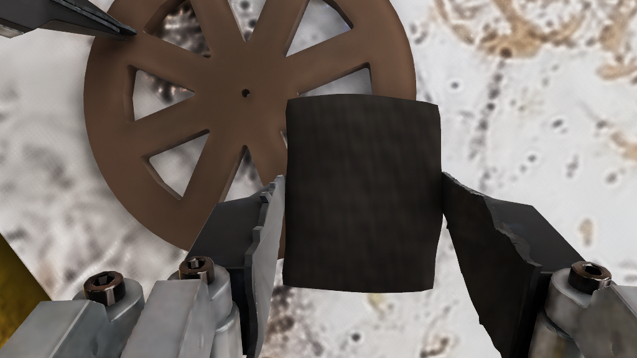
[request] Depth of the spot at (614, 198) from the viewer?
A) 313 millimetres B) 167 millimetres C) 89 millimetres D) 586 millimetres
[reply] B)
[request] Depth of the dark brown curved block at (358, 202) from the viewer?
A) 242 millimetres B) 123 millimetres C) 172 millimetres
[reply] B)
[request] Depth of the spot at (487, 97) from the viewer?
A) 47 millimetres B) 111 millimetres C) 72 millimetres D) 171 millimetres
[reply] D)
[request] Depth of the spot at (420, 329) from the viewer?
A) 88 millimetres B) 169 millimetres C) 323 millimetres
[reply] B)
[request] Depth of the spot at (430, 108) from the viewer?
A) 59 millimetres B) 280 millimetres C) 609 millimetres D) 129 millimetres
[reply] D)
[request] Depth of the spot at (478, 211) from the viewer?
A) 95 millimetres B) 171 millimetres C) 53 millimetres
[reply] A)
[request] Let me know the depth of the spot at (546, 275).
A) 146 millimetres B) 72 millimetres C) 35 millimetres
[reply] B)
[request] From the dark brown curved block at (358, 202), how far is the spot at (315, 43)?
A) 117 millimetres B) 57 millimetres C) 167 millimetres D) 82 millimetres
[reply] D)
